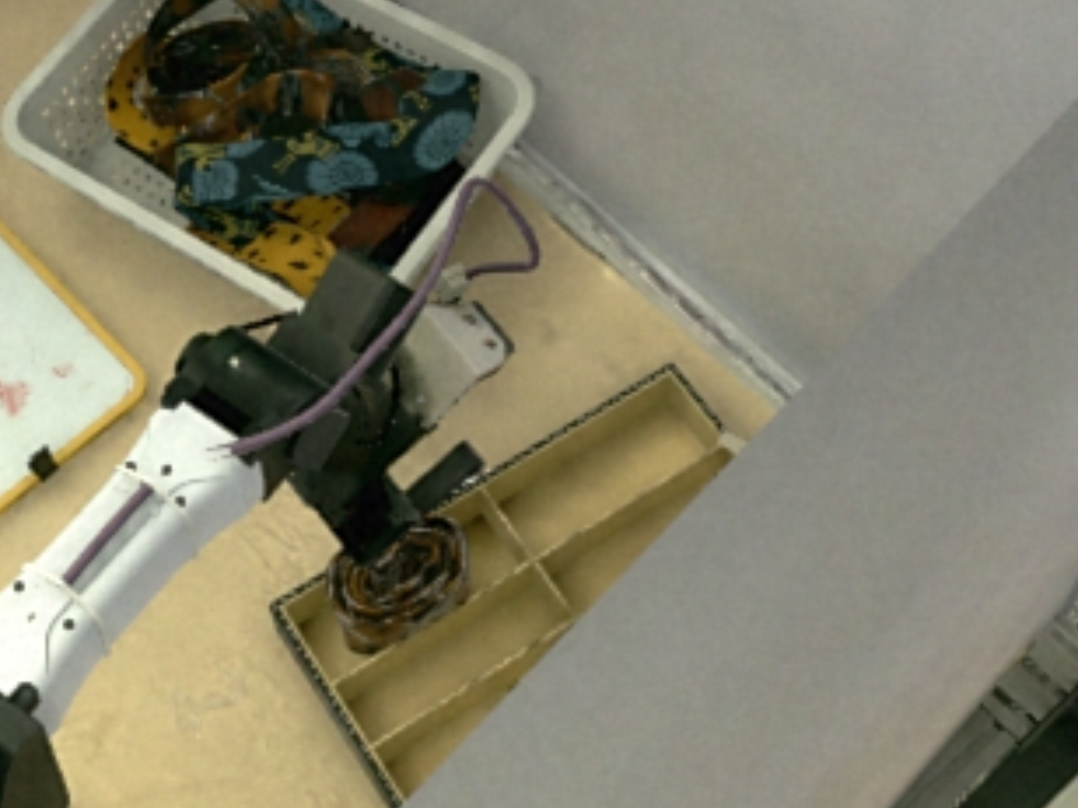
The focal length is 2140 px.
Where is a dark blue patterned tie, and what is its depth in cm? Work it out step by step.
Location: (442, 106)
Edge pixels: (189, 222), (474, 70)
Apparent size = sqrt((474 - 189)^2 + (222 - 70)^2) = 323 px
Real size: about 24.6 cm
Distance from the camera = focal length * real size / apparent size = 2140 * 24.6 / 323 = 163.0 cm
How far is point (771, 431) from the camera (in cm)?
54.9
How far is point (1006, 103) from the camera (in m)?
1.17
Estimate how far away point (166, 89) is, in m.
1.72
